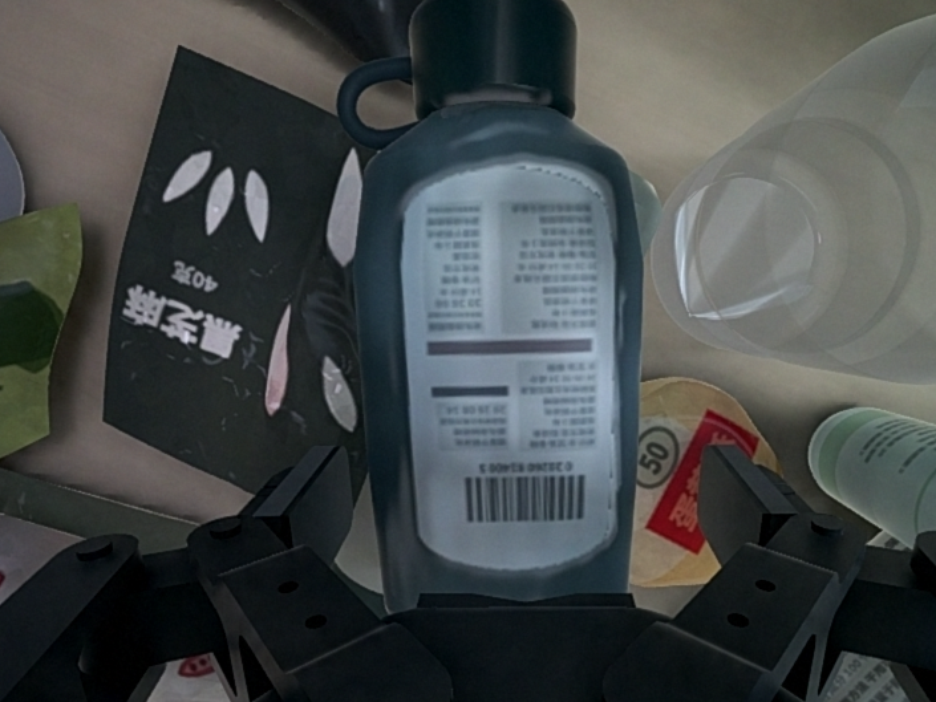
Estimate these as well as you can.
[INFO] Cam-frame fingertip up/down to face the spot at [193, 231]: up
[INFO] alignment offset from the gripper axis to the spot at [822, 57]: right 9 cm, up 11 cm
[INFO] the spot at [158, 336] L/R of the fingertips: left
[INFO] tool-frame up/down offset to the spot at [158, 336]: up 3 cm
